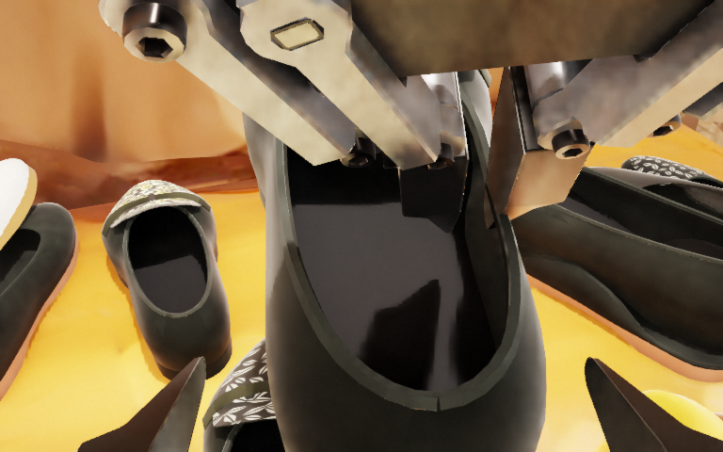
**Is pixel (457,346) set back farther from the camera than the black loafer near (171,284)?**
no

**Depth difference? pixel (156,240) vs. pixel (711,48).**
around 45.8 cm

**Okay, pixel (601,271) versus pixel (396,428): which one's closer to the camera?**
pixel (396,428)

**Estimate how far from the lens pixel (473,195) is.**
around 20.1 cm

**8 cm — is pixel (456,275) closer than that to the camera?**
no

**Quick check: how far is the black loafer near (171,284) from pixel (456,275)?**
around 34.5 cm

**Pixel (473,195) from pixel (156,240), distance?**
around 38.8 cm

